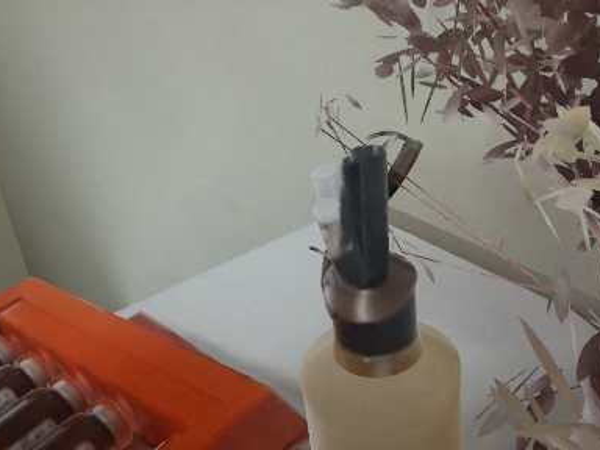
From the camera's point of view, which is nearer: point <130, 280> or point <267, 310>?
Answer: point <267, 310>
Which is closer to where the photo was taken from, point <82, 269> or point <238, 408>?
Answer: point <238, 408>
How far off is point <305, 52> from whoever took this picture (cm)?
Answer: 59
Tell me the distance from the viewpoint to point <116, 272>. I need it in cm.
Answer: 133
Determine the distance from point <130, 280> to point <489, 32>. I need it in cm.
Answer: 115
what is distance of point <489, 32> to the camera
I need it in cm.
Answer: 17
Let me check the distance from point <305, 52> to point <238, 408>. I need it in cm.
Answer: 36
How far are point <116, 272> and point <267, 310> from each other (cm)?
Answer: 91
